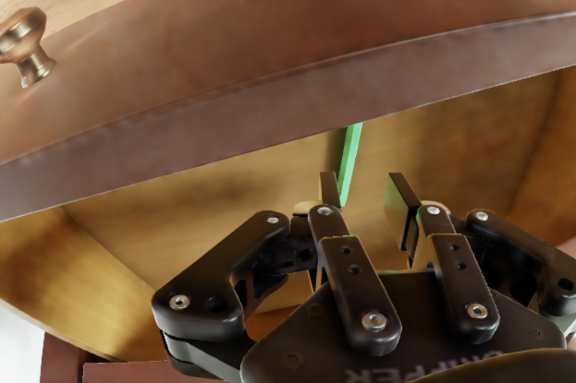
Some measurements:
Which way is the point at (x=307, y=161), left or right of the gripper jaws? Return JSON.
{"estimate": "left"}
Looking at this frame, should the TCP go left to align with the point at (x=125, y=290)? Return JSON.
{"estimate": true}
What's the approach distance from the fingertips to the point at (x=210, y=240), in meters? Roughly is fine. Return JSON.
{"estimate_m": 0.04}
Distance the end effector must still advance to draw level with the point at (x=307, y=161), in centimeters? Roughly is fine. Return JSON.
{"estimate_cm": 3}
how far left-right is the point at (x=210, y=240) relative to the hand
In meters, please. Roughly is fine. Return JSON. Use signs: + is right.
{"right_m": -0.09}
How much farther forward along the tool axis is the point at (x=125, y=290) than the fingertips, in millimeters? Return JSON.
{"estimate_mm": 24}
